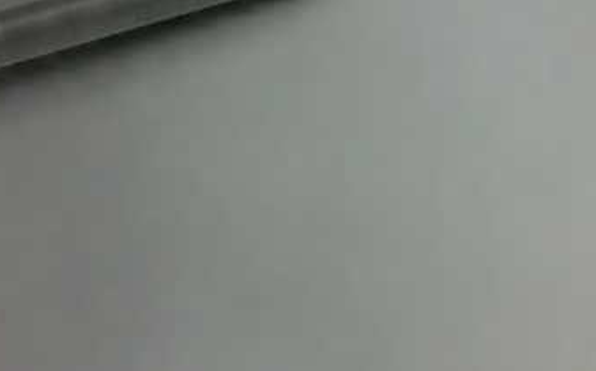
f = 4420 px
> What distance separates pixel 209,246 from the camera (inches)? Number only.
19.1
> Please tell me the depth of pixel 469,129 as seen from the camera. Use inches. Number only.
19.4
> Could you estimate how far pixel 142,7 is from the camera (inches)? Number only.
19.2
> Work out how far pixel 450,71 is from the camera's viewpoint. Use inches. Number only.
19.5
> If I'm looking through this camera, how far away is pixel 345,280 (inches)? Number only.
19.1
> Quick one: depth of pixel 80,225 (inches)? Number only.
19.1
